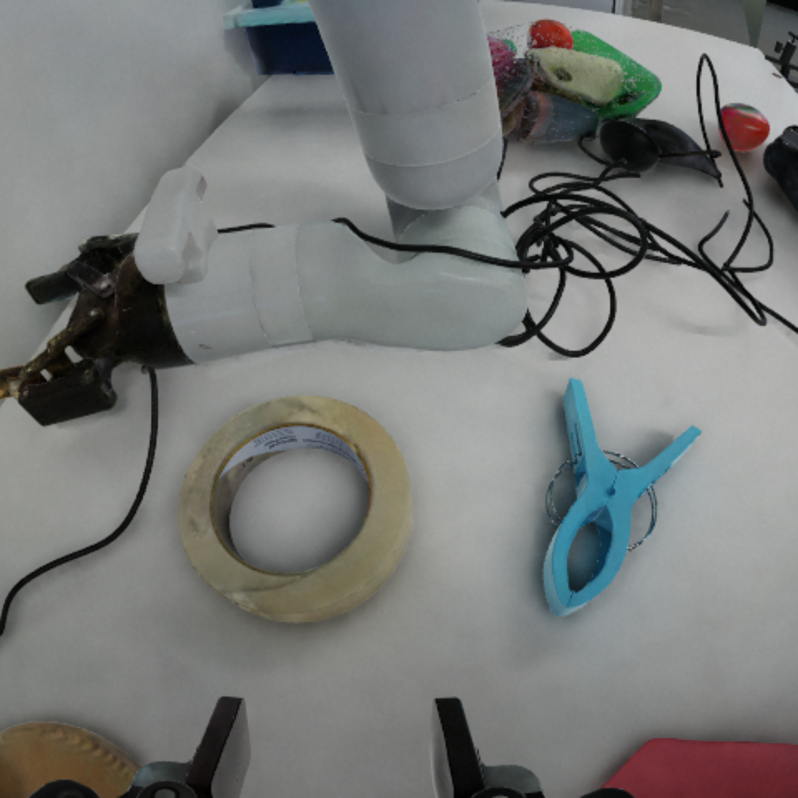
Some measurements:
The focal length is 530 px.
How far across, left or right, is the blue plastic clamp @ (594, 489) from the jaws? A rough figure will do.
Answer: Looks like 12 centimeters to the right.
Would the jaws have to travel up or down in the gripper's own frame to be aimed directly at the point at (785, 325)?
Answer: For pointing at the point at (785, 325), the required vertical shift in gripper coordinates is up.
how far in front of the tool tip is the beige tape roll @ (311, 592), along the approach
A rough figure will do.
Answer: The beige tape roll @ (311, 592) is 10 centimeters ahead.
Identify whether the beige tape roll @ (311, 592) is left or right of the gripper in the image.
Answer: My answer: left.
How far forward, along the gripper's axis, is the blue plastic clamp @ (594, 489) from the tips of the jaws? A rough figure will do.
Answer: The blue plastic clamp @ (594, 489) is 11 centimeters ahead.
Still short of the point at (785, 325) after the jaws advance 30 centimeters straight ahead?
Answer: Nope
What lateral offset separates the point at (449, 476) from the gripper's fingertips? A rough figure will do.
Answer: It comes to 5 centimeters to the right.
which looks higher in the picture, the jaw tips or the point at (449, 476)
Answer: In the picture, the point at (449, 476) appears higher than the jaw tips.
